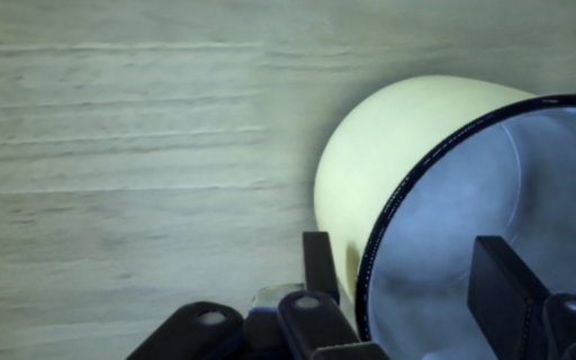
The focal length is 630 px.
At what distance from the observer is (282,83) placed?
0.22 metres

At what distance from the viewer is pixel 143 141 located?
0.22m

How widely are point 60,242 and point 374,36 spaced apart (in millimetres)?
131

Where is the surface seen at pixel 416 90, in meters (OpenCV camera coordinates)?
(0.039, -0.027, 0.195)

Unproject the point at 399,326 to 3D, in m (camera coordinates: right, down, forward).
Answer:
(0.036, 0.048, 0.207)

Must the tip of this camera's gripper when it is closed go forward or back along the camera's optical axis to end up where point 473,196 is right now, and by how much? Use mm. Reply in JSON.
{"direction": "forward", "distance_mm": 58}

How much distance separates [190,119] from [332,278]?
0.10 meters

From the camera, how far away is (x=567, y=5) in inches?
9.00

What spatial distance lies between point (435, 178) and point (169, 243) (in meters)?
0.10

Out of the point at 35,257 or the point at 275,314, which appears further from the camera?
the point at 35,257

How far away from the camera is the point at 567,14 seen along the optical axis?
0.753 feet

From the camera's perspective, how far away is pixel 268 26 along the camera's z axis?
213 mm

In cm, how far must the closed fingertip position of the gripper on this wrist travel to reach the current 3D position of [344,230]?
1.7

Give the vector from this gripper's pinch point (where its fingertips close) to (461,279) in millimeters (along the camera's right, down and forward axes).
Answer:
(35, 14, 66)

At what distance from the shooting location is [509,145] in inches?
8.97

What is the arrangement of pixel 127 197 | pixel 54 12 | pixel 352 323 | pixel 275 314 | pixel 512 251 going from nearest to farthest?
pixel 275 314 < pixel 512 251 < pixel 54 12 < pixel 127 197 < pixel 352 323

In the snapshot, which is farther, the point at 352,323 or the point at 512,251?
the point at 352,323

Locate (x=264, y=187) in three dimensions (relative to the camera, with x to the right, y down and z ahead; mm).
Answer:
(-8, 3, 230)

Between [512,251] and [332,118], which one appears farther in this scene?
[332,118]

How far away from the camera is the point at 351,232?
0.561 feet

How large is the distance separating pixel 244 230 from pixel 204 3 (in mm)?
81

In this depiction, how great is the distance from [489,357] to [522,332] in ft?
0.23

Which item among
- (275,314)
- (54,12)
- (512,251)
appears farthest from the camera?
(54,12)

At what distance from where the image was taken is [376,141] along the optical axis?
18.0 cm

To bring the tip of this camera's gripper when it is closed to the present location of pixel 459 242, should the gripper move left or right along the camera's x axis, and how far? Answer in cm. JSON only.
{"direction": "right", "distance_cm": 3.4}

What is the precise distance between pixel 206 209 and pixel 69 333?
0.225ft

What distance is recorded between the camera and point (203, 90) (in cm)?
21.6
